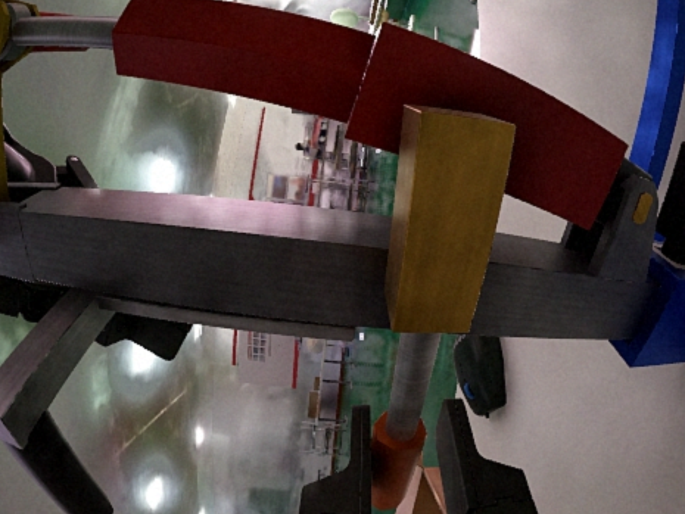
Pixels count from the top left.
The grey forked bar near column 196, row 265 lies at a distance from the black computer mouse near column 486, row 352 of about thirty centimetres.
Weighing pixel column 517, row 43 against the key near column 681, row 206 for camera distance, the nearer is the key near column 681, row 206.
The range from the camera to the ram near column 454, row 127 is four centimetres.
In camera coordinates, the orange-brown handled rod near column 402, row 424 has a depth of eight centimetres.
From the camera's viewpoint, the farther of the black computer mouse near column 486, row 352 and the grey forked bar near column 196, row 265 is the black computer mouse.
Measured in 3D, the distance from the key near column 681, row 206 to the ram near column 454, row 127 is nine centimetres.
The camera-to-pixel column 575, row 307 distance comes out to eight centimetres.
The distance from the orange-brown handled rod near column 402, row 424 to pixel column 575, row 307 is five centimetres.
